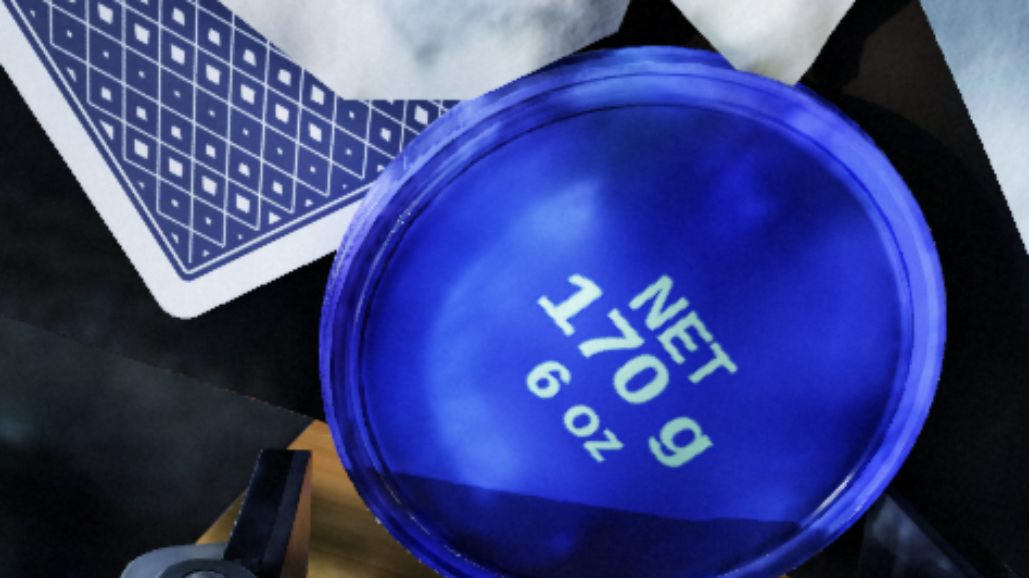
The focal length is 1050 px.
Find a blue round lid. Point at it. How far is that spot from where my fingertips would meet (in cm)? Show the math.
Where the fingertips would meet: pixel (576, 491), depth ≈ 17.4 cm
Blue round lid: pixel (537, 268), depth ≈ 13.9 cm
Forward = object depth − fingertip depth = 13.9 − 17.4 = -3.5 cm
Right of the fingertips ≈ -0.9 cm
Down from the fingertips ≈ -3.4 cm
Distance = √(forward² + right² + down²) = √((-3.5)² + (-0.9)² + (-3.4)²) = 5.0 cm
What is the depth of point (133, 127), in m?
0.137
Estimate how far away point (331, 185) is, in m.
0.140
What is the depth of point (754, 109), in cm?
13.0
